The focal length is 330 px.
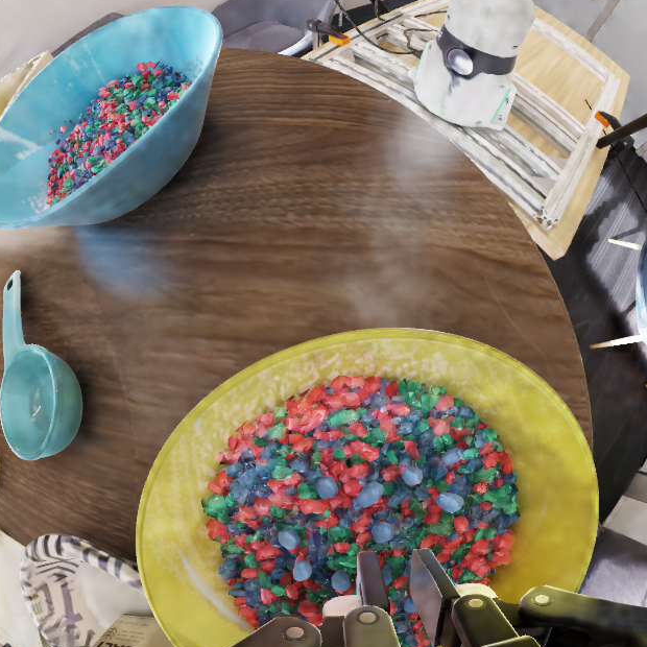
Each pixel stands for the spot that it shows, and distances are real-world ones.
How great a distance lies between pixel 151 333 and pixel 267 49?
145.2 cm

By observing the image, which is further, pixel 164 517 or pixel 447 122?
pixel 447 122

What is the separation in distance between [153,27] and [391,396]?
0.28 m

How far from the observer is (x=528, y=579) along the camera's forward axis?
0.10 meters

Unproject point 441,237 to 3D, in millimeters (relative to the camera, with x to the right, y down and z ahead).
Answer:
(65, -48, 172)

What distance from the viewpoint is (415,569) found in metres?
0.09

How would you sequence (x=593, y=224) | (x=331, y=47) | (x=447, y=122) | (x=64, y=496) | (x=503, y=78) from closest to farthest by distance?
(x=64, y=496), (x=503, y=78), (x=447, y=122), (x=331, y=47), (x=593, y=224)

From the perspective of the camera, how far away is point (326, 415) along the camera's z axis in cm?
11.4

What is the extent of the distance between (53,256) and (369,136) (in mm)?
224

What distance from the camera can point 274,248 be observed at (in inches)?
6.74

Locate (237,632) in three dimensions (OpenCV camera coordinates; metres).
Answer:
(-0.039, 0.134, 0.097)

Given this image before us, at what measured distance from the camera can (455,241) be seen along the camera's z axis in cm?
17.1

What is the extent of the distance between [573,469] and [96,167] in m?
0.29

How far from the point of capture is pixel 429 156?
0.596 feet

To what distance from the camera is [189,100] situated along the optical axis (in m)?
0.12

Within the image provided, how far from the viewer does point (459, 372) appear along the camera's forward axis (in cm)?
10.5

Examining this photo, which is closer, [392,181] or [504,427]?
[504,427]
